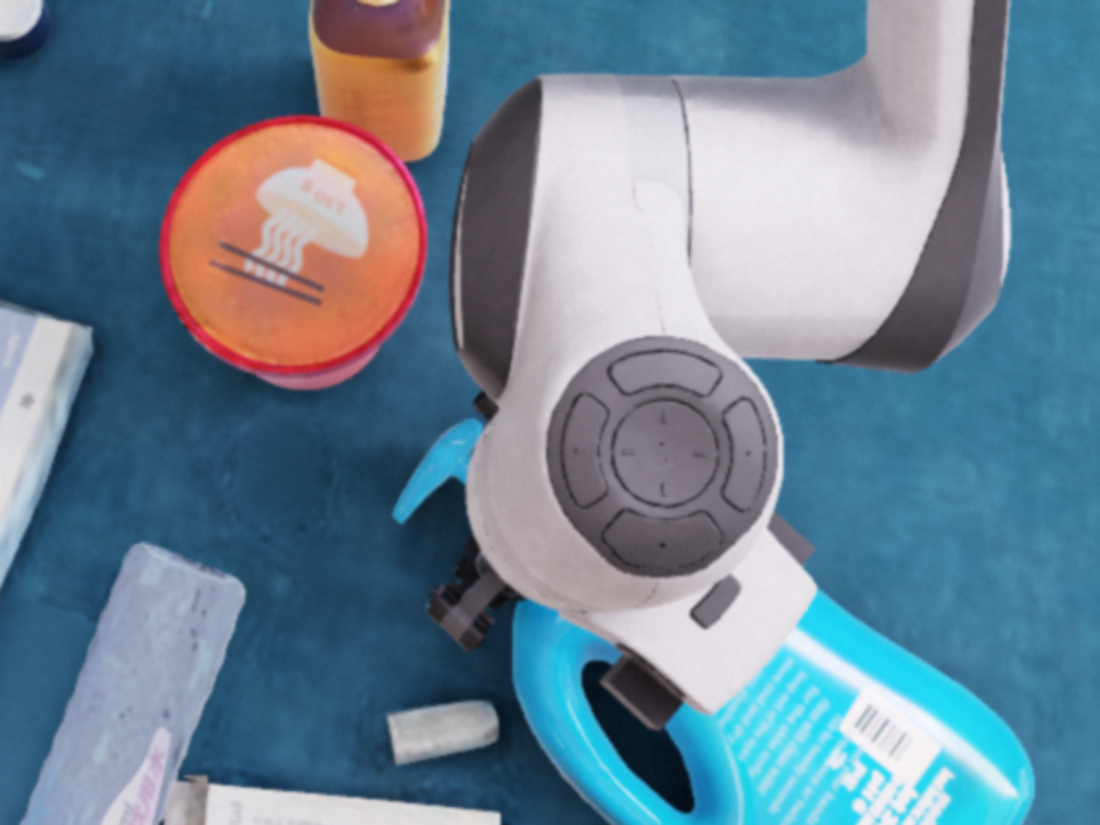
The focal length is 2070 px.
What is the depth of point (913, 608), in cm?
96.1
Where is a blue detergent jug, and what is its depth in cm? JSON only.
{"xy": [825, 736], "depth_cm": 87.7}
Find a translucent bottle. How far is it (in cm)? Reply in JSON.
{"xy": [179, 665], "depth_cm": 92.2}
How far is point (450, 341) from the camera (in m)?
1.014
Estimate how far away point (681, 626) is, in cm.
74.2
